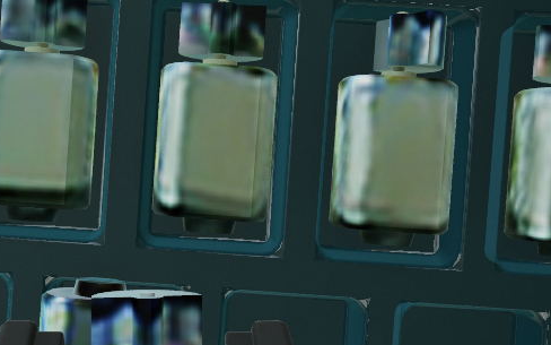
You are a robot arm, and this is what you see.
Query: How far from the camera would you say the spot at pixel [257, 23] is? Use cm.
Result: Around 15.1 centimeters
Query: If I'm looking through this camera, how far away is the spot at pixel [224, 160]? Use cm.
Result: Around 14.3 centimeters
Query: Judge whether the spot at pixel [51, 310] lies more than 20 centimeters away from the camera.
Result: No
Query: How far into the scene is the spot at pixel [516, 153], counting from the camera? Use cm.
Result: Around 15.5 centimeters
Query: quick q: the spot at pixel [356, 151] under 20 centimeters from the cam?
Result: Yes
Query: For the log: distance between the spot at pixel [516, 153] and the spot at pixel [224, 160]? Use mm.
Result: Around 51 millimeters
